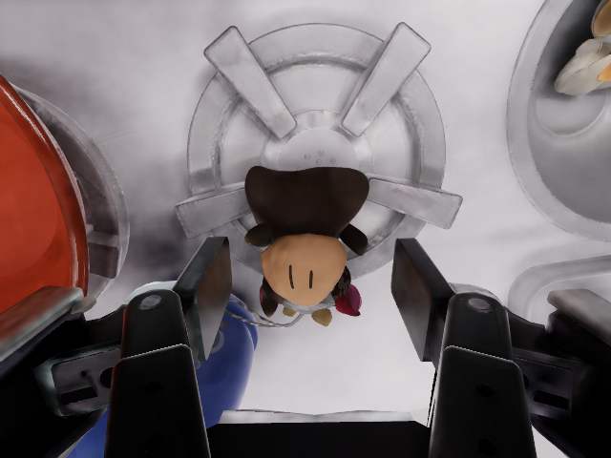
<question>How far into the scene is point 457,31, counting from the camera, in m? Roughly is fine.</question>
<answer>About 0.17 m.</answer>
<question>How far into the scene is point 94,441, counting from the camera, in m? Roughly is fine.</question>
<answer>About 0.11 m.</answer>
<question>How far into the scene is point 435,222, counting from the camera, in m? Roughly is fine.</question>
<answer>About 0.17 m.</answer>
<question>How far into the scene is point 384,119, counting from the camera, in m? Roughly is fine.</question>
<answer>About 0.17 m.</answer>
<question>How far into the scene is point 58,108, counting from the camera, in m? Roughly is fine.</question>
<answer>About 0.17 m.</answer>
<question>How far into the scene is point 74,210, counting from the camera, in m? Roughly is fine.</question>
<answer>About 0.11 m.</answer>
